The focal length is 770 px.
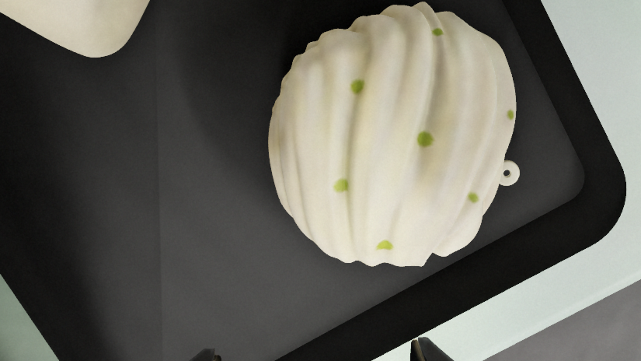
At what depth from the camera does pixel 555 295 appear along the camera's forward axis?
182 millimetres

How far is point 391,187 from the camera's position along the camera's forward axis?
0.499ft

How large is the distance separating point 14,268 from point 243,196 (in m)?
0.058

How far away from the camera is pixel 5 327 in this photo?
0.190m

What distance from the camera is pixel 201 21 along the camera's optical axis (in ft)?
0.610

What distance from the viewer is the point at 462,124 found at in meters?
0.150

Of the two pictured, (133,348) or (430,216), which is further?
(133,348)

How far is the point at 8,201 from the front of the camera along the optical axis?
0.635 ft

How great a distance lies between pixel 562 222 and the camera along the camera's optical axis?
0.188 meters

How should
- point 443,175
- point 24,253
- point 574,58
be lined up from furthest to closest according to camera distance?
point 24,253 → point 574,58 → point 443,175

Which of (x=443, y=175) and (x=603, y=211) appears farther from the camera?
(x=603, y=211)

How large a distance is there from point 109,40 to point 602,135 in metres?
0.113

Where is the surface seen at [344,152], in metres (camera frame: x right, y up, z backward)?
(0.005, 0.005, -0.154)

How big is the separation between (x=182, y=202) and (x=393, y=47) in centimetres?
7.1

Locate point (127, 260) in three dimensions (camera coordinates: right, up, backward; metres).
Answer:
(-0.049, -0.020, -0.197)

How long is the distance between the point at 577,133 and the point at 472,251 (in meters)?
0.039

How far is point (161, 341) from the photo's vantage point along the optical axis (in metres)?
0.200

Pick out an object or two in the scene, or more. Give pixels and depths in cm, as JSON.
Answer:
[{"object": "ridged white bun", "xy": [391, 168], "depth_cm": 15.1}]
